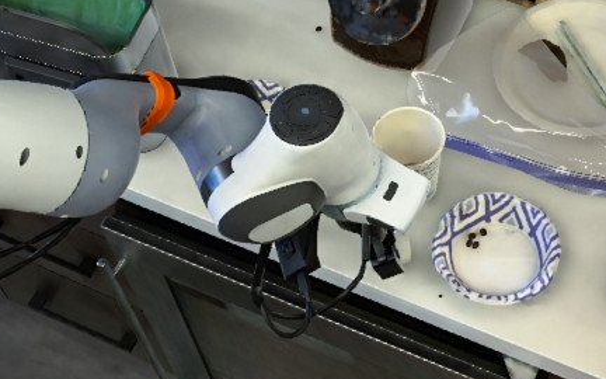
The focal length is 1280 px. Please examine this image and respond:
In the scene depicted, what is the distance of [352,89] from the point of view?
1718mm

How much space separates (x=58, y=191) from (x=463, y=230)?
25.98 inches

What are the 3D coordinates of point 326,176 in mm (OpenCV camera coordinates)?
(23, -13, 1250)

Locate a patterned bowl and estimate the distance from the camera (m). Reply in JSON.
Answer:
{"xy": [488, 271], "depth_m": 1.556}

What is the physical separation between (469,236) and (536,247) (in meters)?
0.082

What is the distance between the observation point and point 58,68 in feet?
5.185

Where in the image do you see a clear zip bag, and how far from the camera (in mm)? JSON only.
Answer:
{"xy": [547, 120], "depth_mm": 1575}

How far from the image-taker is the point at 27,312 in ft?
8.453

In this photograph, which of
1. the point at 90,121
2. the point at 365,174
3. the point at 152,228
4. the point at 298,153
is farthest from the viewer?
the point at 152,228

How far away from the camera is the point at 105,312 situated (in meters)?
2.229

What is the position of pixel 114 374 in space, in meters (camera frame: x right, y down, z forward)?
(-0.366, 0.358, 2.486)

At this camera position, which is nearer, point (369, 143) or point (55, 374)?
point (369, 143)

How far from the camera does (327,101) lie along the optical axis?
122.1cm

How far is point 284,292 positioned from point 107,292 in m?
0.584

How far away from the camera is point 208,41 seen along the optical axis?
178.7 cm

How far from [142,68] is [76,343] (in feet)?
3.552

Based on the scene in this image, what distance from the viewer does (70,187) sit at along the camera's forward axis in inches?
41.71

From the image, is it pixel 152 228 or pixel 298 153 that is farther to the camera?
pixel 152 228

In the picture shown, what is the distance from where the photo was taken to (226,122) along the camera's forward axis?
1276mm
